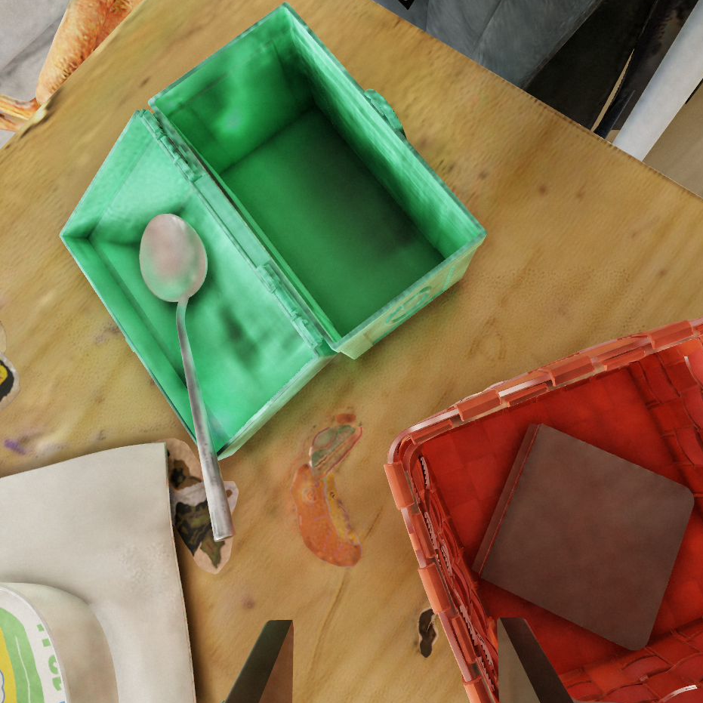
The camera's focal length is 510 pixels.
Input: How far do the arm's fingertips sit from the small book in mm? Answer in a sentence.
Output: The separation between the fingertips and the small book measures 135 mm.
Input: Please estimate the fingertips' distance from the metal spoon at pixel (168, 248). Answer in mm. Tell me briefly.
Output: Distance from the fingertips to the metal spoon: 224 mm.
Input: How far forward until the jaws are level with the spot at pixel (303, 645) in mm? Answer in a sentence.
Output: The forward offset of the spot at pixel (303, 645) from the gripper's fingertips along the approach axis is 116 mm.
Input: right shift needed to reach the spot at pixel (510, 279)? Return a boolean.
Output: true
Input: Where is the spot at pixel (510, 279) vertically relative to where my hand is pointing, in the wrist camera image in mm? Answer in a sentence.
Output: Seen from the wrist camera, the spot at pixel (510, 279) sits off the gripper axis vertically, at 117 mm up.
Input: What side-to-side motion aligns the claw with the spot at pixel (303, 645) in mm? Answer in a sentence.
Output: For the fingers to line up with the spot at pixel (303, 645), the hand should shift 39 mm left.
